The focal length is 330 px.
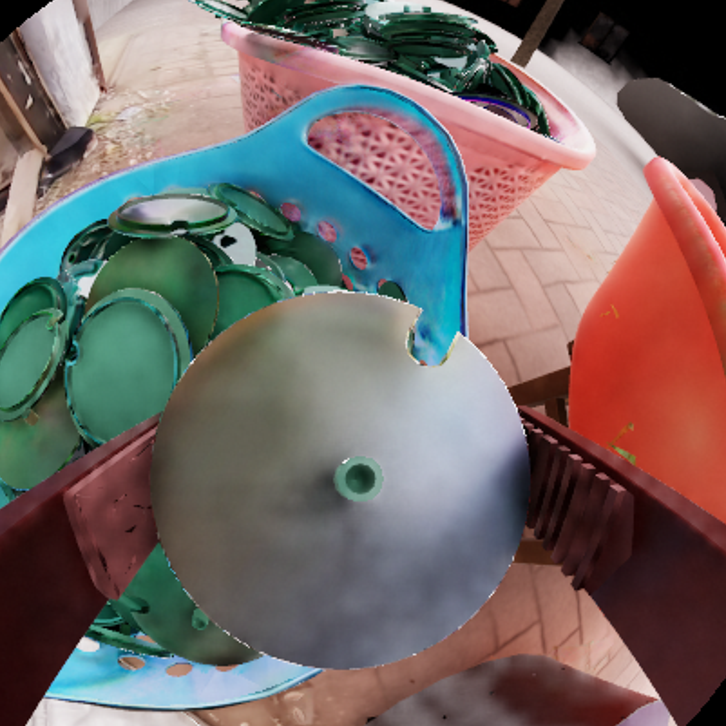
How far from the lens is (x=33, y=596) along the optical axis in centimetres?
1.8

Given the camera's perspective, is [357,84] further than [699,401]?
Yes

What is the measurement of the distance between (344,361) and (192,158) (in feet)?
0.855

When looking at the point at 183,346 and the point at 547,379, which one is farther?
the point at 547,379

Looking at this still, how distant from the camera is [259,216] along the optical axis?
228 mm

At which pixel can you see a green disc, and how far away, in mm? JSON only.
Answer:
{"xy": [294, 518], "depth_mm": 51}

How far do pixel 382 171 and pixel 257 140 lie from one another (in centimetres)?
10.1

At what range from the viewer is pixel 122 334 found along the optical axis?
12.1 centimetres

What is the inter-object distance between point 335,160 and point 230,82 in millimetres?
1064

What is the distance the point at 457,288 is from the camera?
19.4cm

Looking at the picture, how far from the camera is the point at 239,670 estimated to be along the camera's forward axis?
0.124m

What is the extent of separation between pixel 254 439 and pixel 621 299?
29.8 cm

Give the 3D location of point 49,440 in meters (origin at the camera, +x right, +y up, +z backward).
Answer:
(-0.152, -0.034, -0.108)

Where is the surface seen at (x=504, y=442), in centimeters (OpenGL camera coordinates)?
(2.9, -1.6, -6.3)

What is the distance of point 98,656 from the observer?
100 millimetres

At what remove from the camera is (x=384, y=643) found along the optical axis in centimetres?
4.6

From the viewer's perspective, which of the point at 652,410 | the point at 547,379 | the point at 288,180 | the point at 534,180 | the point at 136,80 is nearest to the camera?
the point at 652,410

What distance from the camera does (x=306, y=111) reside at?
0.182 metres
